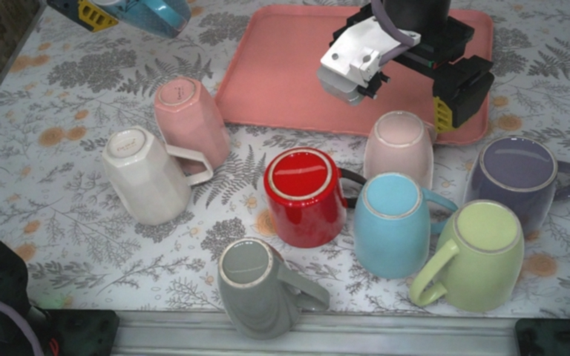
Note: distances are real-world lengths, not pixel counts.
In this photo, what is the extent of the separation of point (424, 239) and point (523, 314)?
123 millimetres

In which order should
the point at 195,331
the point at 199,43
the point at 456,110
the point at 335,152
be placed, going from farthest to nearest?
the point at 199,43
the point at 335,152
the point at 195,331
the point at 456,110

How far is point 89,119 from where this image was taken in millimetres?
792

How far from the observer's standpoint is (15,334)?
1.618 ft

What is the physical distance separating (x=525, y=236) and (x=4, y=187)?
681mm

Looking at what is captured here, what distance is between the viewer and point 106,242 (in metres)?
0.648

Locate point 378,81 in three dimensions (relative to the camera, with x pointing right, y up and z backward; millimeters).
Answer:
(77, 79, -424)

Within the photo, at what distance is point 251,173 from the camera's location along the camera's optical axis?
2.227ft

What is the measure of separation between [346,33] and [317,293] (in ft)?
0.806

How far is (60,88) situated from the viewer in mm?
847

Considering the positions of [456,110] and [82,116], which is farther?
[82,116]

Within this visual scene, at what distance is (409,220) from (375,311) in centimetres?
11.5

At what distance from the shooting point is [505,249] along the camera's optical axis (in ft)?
1.478

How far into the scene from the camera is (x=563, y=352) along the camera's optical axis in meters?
0.469

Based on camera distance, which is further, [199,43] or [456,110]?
[199,43]

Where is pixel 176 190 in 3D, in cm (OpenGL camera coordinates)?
(-13.3, -1.5, -63.1)

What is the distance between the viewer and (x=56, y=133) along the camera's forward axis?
0.784 m
